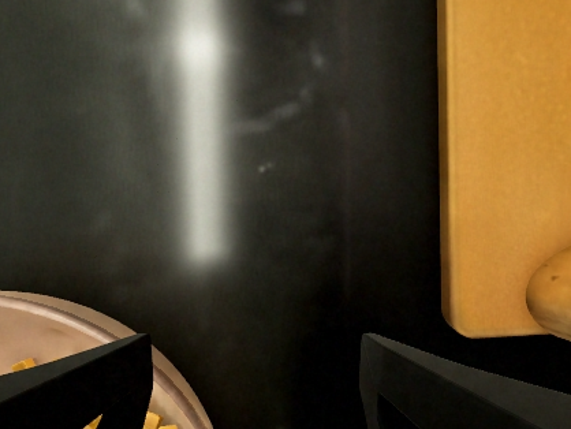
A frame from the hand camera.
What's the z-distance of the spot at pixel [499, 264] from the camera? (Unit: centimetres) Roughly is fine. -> 17 centimeters
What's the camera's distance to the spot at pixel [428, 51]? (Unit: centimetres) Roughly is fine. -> 17 centimeters
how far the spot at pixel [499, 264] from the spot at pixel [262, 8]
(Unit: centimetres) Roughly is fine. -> 14 centimeters
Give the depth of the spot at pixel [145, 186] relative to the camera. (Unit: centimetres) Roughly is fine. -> 17 centimeters
